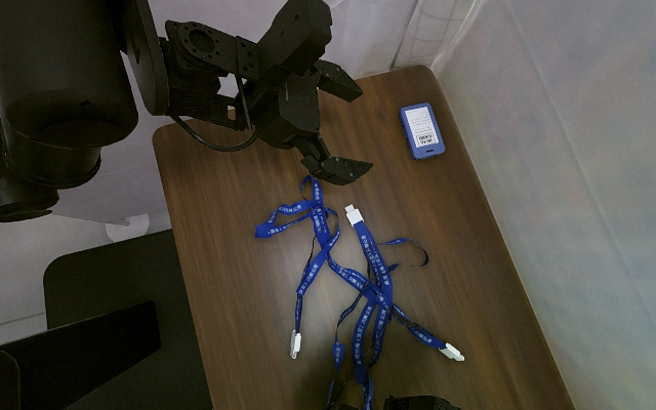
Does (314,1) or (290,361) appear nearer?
(314,1)

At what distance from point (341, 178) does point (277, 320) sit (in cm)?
29.1

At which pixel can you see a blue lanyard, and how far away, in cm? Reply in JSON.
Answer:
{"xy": [360, 335], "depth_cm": 46.7}

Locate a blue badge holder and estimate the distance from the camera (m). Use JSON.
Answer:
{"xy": [421, 122], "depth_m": 0.541}

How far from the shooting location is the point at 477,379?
472 millimetres

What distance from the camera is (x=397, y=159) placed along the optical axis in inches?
21.22

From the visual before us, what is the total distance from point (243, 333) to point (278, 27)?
0.452m

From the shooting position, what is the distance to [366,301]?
0.483m

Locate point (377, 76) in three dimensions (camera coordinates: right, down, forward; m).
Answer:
(0.107, -0.276, 0.567)

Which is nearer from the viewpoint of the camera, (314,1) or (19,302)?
(314,1)

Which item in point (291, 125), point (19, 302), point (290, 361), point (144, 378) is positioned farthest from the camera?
point (19, 302)

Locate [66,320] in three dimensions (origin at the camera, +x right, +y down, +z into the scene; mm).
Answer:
(-798, 352, 806)

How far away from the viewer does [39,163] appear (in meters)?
0.270

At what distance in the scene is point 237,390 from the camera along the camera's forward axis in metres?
0.440

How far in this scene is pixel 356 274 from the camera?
0.486m

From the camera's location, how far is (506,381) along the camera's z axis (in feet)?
1.561

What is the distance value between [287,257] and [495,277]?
40.1 cm

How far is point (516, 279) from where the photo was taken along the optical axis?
0.512m

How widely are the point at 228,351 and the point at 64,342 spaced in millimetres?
353
